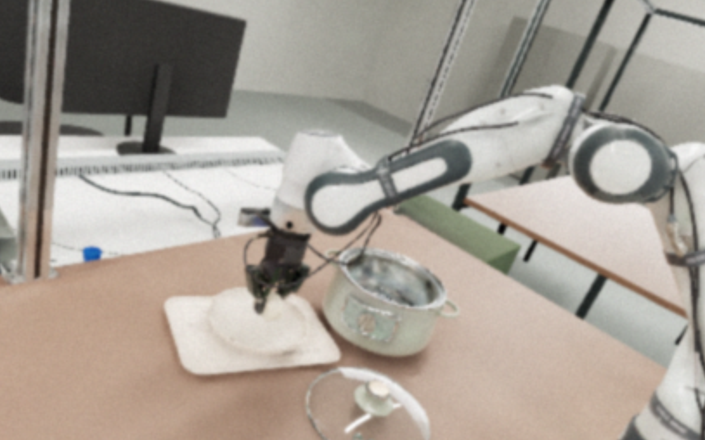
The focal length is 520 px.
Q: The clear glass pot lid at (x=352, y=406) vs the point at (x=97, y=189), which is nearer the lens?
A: The clear glass pot lid at (x=352, y=406)
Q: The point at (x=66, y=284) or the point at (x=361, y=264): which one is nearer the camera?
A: The point at (x=66, y=284)
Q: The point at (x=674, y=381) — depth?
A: 31.4 in
